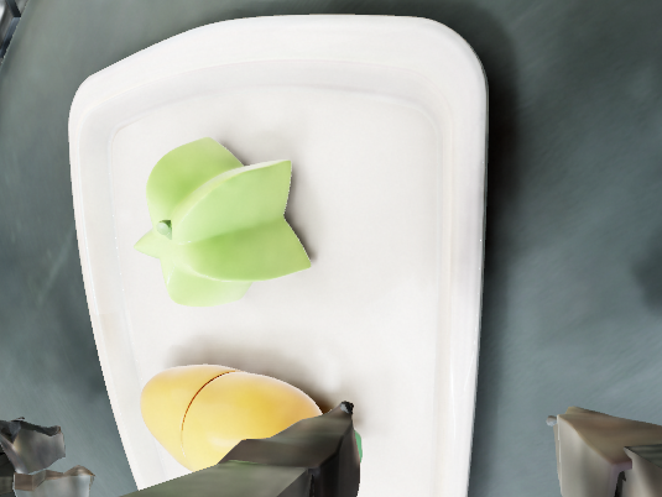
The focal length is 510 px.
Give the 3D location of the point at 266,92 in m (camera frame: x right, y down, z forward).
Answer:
(-0.019, -0.043, 0.138)

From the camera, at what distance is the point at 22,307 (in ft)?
0.825

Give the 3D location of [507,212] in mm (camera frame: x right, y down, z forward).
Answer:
(41, -9, 115)

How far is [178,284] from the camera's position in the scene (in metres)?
0.128

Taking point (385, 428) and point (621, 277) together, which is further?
point (385, 428)

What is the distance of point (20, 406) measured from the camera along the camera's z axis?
0.295 meters

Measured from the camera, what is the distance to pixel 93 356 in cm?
22.1

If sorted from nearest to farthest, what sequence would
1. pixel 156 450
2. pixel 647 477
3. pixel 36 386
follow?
pixel 647 477, pixel 156 450, pixel 36 386

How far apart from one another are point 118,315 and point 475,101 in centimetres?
15.5

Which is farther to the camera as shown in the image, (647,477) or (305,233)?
(305,233)

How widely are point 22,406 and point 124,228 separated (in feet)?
0.661

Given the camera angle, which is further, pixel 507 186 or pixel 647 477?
pixel 507 186

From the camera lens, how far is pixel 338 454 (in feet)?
0.221

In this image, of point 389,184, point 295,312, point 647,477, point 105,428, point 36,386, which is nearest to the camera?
point 647,477

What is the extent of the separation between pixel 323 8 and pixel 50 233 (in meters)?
0.164

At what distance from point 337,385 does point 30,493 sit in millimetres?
115

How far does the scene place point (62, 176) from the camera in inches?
7.95

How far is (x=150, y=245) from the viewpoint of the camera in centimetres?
12.7

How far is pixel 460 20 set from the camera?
0.362 ft

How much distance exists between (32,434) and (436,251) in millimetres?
184

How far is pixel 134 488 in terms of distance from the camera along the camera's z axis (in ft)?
0.782

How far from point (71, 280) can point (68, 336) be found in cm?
3.3

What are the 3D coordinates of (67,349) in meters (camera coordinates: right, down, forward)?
(-0.134, 0.045, 0.234)
